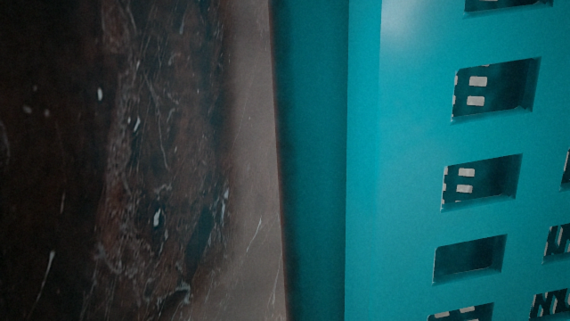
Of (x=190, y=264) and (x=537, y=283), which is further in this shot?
(x=190, y=264)

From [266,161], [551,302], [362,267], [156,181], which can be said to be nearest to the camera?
[362,267]

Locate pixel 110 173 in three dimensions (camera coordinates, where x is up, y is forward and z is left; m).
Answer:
(-0.004, 0.195, 0.055)

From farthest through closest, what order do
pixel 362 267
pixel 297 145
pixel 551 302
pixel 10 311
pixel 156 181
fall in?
pixel 551 302 > pixel 156 181 > pixel 10 311 > pixel 362 267 > pixel 297 145

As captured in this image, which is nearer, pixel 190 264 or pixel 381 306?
pixel 381 306

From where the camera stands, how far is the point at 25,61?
149mm

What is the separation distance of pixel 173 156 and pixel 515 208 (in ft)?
0.604

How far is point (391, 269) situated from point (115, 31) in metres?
0.143

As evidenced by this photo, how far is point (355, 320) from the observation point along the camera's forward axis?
7.0 centimetres

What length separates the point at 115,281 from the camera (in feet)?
0.684

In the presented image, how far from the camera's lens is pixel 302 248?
51 mm

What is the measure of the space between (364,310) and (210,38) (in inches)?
7.89

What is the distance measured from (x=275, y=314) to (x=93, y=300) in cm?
25.7

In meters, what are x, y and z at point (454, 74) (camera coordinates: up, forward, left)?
(0.008, 0.056, -0.015)

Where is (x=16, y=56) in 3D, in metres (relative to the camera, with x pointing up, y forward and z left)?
(0.025, 0.146, 0.064)

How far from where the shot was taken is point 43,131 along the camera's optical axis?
0.160 meters

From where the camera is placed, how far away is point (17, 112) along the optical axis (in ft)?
0.490

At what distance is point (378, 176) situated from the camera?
0.198 ft

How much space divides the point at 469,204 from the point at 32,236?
0.131 metres

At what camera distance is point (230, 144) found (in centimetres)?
29.6

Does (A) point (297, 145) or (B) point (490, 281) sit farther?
(B) point (490, 281)

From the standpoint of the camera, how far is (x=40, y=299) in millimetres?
170
